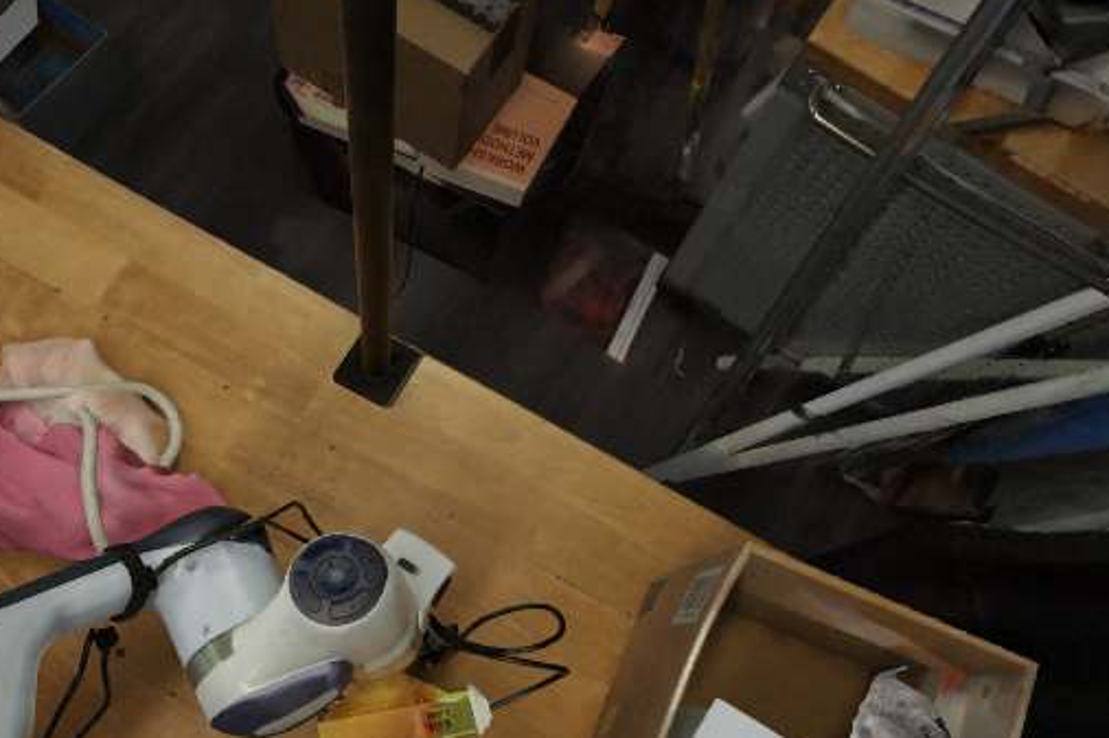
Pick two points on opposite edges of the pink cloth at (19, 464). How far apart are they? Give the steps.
Real size ≈ 15.1 cm
Edge pixels: (4, 549), (30, 405)
Size in the image = √((30 − 4)² + (549 − 405)²) = 146 px
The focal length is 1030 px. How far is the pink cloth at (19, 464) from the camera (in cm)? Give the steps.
Depth = focal length × real size / size in the image = 1030 × 15.1 / 146 = 106.5 cm
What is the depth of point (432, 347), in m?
2.129
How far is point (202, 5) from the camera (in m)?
2.310
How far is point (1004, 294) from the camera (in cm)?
148.0
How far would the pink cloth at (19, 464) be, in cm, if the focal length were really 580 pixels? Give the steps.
Depth = focal length × real size / size in the image = 580 × 15.1 / 146 = 60.0 cm
